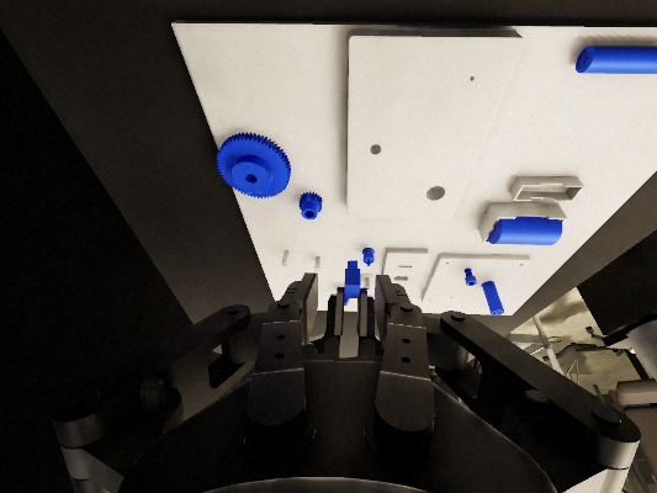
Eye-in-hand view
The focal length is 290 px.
The straight-line distance between the blue thick cylinder seen at 547,229 and the blue block seen at 354,275 is 19 cm.
Looking through the camera, the blue rod seen at 631,58 is about 17 cm away.
The distance from the camera to the blue block seen at 354,275 comes out to 23 cm.
The spot at pixel 480,427 sits 6 cm from the camera.
